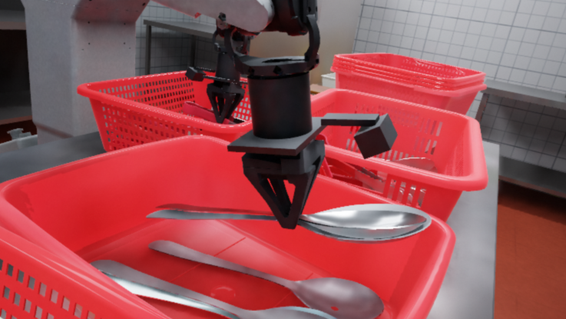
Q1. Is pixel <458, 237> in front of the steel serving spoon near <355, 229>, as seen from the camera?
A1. No

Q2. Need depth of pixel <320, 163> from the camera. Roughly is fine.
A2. 41 centimetres

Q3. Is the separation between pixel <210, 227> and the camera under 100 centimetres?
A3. Yes

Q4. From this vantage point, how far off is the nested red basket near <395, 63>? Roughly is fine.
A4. 143 centimetres

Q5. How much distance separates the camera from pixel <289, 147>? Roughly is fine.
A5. 34 centimetres

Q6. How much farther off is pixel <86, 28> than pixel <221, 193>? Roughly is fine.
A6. 29 centimetres

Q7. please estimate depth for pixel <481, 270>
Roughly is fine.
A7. 59 centimetres

